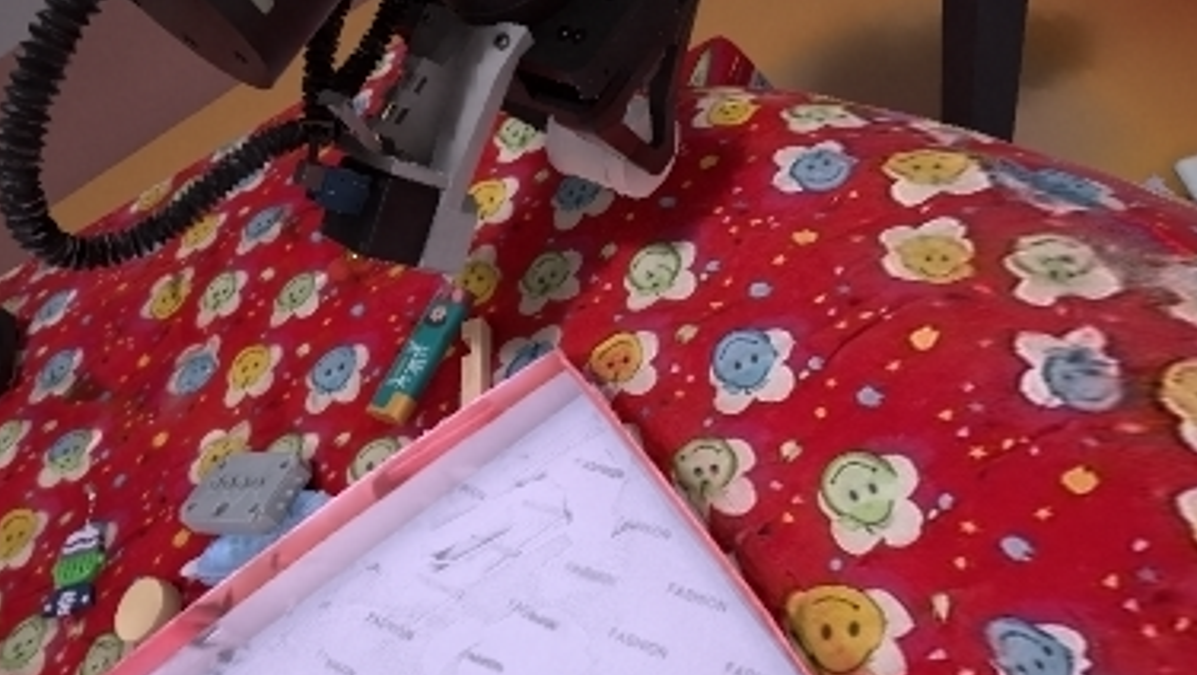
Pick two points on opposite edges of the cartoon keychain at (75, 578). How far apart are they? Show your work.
Physical span ≈ 4.7 cm
Edges: (66, 614), (90, 525)
Apparent span = √((90 − 66)² + (614 − 525)²) = 92 px
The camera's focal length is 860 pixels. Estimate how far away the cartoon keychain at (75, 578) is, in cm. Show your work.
Depth = focal length × physical span ÷ apparent span = 860 × 4.7 ÷ 92 = 43.9 cm
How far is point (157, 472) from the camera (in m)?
0.475
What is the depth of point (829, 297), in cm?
36.4
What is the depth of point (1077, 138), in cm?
92.1
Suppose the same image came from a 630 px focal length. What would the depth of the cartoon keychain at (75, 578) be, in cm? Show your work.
Depth = focal length × physical span ÷ apparent span = 630 × 4.7 ÷ 92 = 32.2 cm
